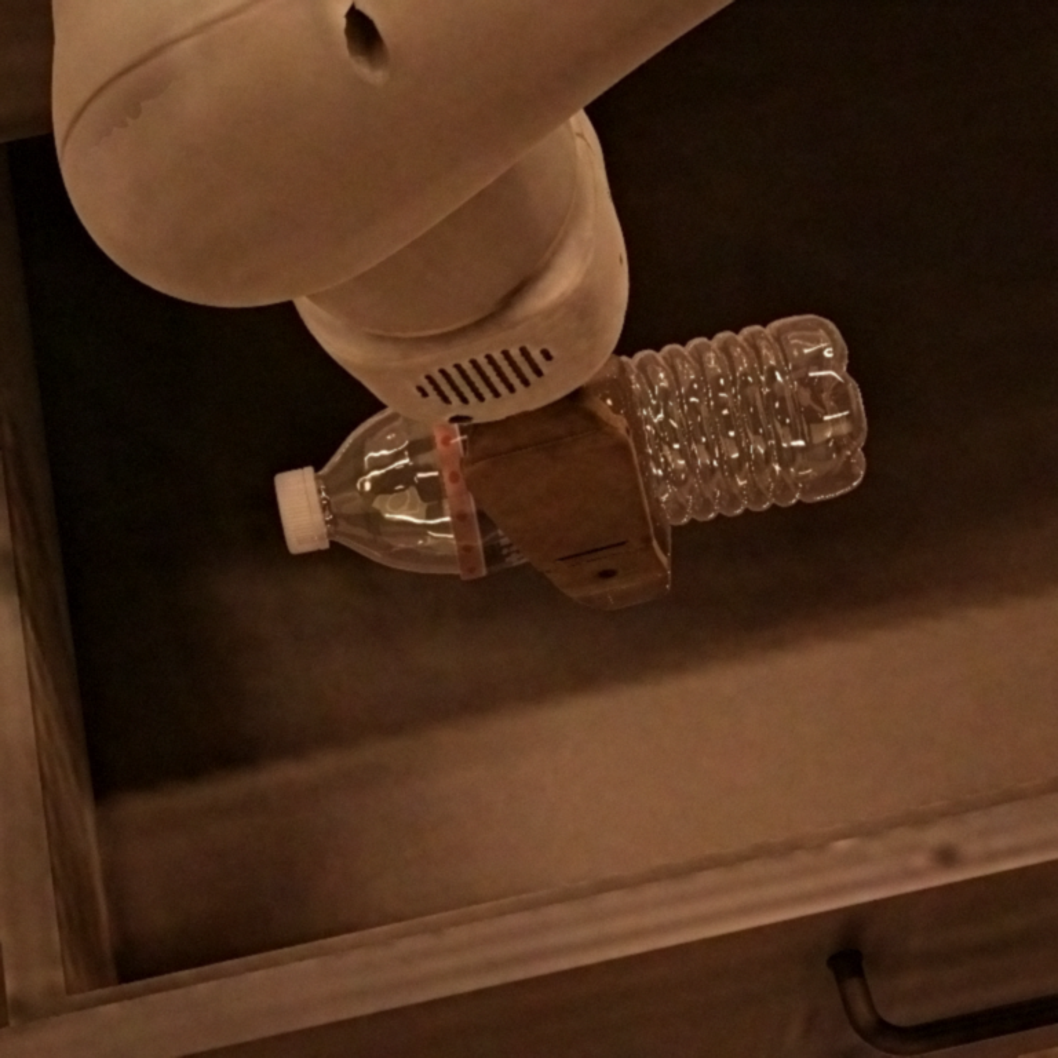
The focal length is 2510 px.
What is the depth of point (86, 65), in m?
0.477
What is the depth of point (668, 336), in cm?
92.9
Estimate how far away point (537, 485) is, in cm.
66.9
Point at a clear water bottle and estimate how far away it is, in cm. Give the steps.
Position in the image: (734, 420)
Edge pixels: (729, 330), (771, 505)
Apparent size = √((771 - 729)² + (505 - 330)²) = 180 px
Physical size ≈ 6.1 cm
Depth = focal length · physical size / apparent size = 2510 · 6.1 / 180 = 85.1 cm
